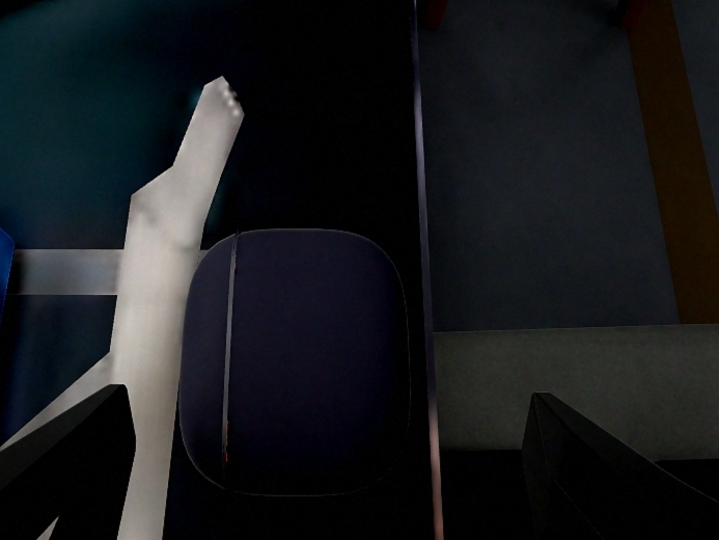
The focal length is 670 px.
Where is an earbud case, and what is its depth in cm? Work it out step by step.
Pixel: (300, 324)
Opposite edges: (294, 228), (294, 496)
Apparent size = 496 - 228 = 268 px
Actual size ≈ 5.5 cm
Depth = focal length · actual size / apparent size = 670 · 5.5 / 268 = 13.8 cm
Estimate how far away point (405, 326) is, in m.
0.141
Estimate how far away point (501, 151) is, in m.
1.044
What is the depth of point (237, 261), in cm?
14.1
